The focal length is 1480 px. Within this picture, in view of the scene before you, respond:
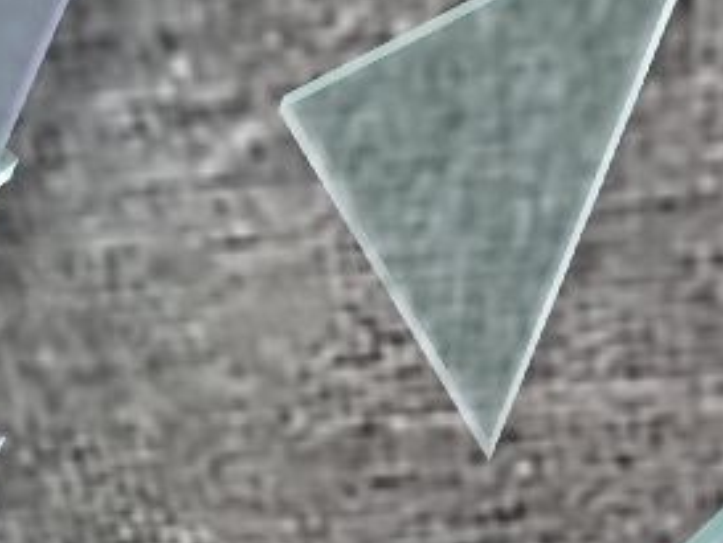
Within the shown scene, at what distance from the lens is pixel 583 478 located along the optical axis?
20.3cm

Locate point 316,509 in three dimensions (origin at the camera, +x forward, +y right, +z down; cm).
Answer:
(20.9, -0.6, 3.4)

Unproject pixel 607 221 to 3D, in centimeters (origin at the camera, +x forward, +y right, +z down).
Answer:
(18.4, 3.1, -0.6)

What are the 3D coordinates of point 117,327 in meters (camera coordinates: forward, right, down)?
(0.197, -0.032, 0.007)

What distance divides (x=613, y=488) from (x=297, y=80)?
0.07 metres

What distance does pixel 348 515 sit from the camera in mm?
209

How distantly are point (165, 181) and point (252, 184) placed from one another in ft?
0.04

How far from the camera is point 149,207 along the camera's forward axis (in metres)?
0.19

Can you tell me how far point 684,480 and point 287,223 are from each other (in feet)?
0.21

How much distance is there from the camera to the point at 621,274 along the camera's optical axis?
0.19m

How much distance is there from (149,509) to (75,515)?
11mm

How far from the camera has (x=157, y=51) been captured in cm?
17.8

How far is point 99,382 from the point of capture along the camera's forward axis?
20.2 centimetres

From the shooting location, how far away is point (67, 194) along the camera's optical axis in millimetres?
188

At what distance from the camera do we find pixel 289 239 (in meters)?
0.19

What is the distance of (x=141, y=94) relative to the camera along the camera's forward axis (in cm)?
18.1
